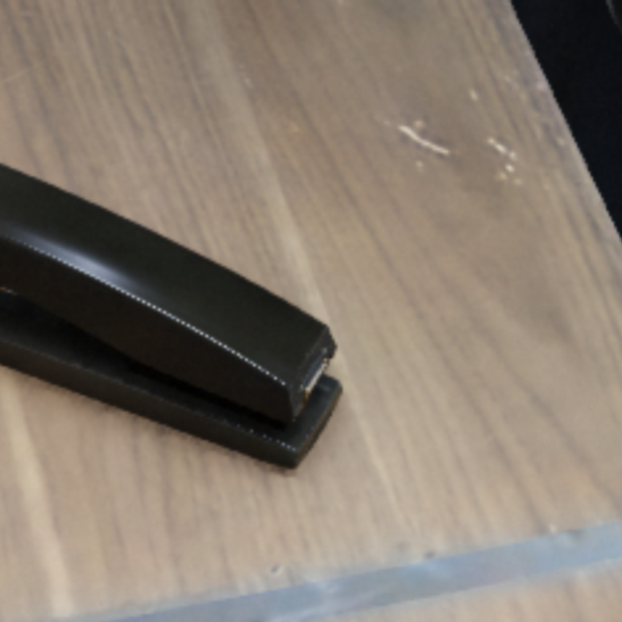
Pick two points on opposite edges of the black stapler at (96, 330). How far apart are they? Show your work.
True size ≈ 6.0 cm
Edges: (73, 392), (136, 223)
Apparent size = √((136 - 73)² + (392 - 223)²) = 180 px
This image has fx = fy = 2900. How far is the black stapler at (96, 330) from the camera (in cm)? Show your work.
Depth = focal length × true size / apparent size = 2900 × 6.0 / 180 = 96.7 cm
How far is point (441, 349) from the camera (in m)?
0.965
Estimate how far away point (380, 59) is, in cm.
105.3
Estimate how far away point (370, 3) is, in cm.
107.2
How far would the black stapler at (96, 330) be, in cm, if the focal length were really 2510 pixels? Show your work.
Depth = focal length × true size / apparent size = 2510 × 6.0 / 180 = 83.7 cm
